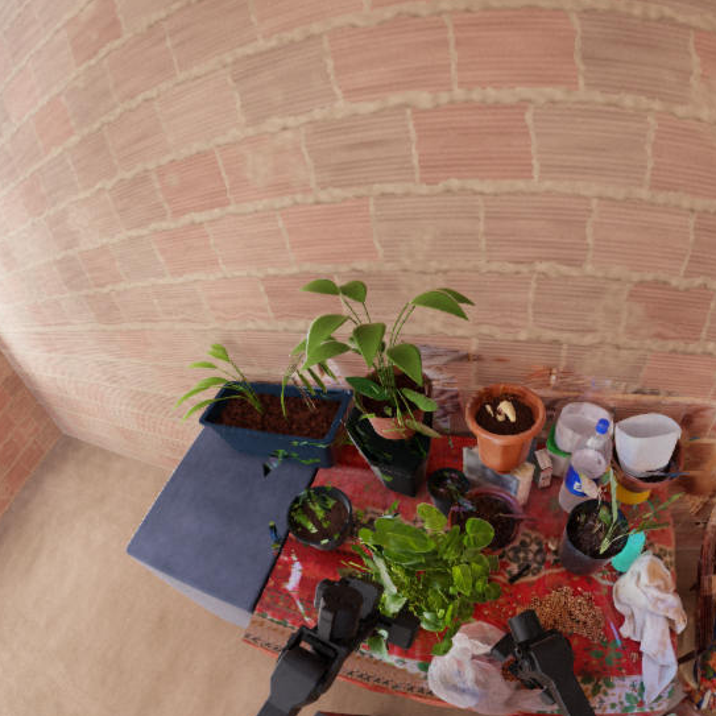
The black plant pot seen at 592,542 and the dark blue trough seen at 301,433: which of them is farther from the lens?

The dark blue trough.

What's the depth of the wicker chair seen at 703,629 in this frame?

~65 centimetres.

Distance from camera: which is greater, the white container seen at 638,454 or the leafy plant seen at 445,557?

The white container.

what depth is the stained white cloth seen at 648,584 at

~67 centimetres.

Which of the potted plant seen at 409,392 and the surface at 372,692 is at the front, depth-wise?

The potted plant seen at 409,392.

